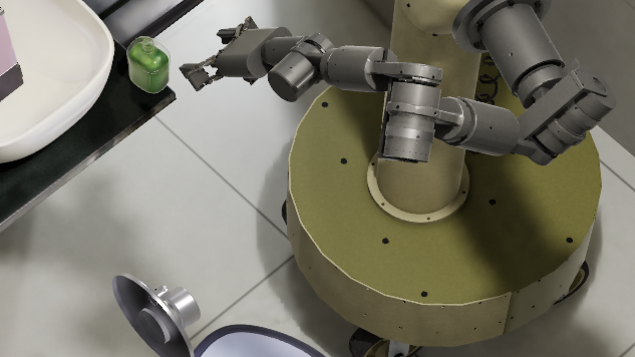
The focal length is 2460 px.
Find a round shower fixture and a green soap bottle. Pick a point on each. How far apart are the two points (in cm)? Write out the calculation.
Round shower fixture: at (165, 331), depth ≈ 357.3 cm
Green soap bottle: at (153, 56), depth ≈ 410.0 cm
Gap across the image ≈ 45.5 cm
Depth gap = 410.0 - 357.3 = 52.7 cm
Straight-line distance = √(gap across the image² + depth gap²) = √(45.5² + 52.7²) = 69.6 cm
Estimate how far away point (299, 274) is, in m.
4.869
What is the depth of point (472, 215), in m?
4.557
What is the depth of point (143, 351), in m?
4.748
